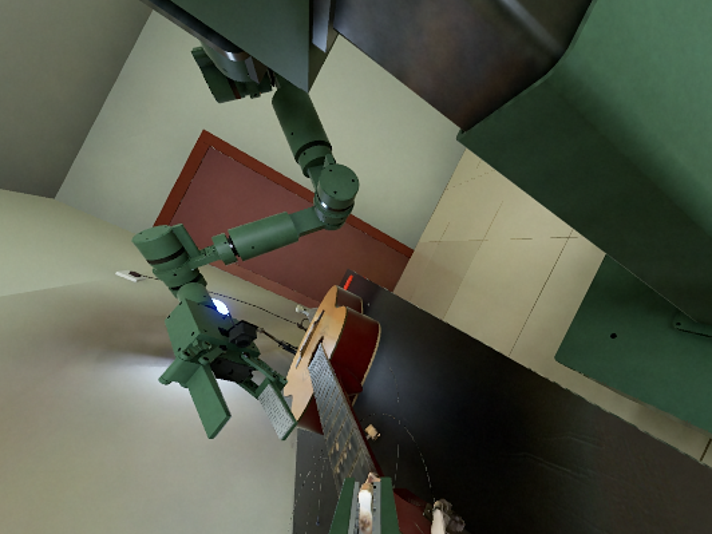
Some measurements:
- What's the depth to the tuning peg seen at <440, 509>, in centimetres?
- approximately 14.0 centimetres
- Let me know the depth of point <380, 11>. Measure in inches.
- approximately 9.0 inches
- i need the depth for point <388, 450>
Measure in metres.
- approximately 0.356 metres
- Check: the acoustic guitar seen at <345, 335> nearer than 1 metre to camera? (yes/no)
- yes
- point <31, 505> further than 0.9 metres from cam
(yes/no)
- no
